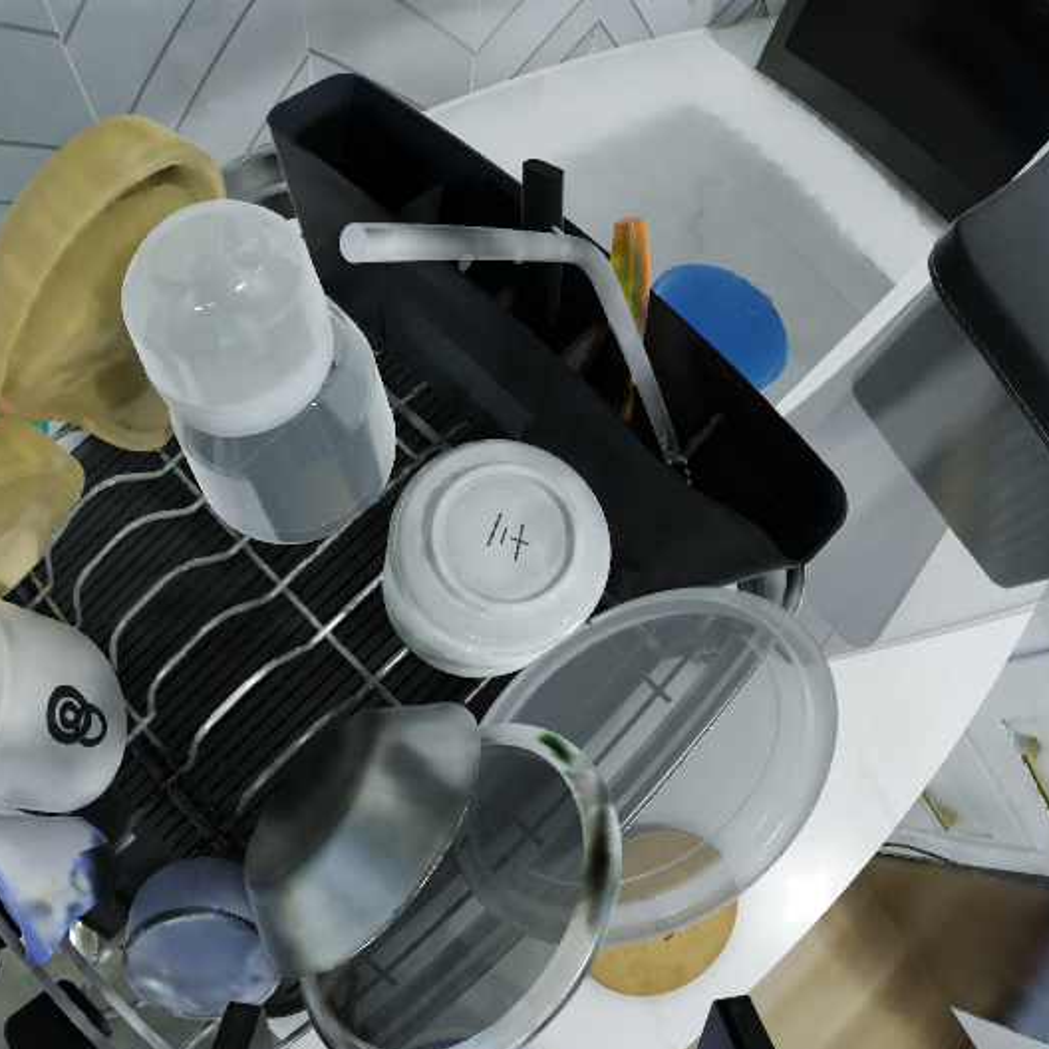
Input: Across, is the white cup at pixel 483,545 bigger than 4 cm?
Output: yes
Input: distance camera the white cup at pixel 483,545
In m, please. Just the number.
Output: 0.217
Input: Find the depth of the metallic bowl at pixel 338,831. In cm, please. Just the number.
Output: 18.9
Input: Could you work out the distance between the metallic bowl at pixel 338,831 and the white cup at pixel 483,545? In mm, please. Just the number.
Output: 103
